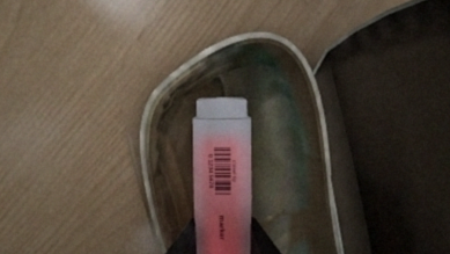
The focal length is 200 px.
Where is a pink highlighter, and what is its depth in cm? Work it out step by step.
Position in the image: (212, 183)
Edge pixels: (195, 218), (250, 218)
Apparent size = 250 − 195 = 55 px
Real size ≈ 2.4 cm
Depth = focal length × real size / apparent size = 200 × 2.4 / 55 = 8.7 cm
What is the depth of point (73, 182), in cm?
11.2
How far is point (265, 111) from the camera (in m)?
0.117
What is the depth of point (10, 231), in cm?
10.9
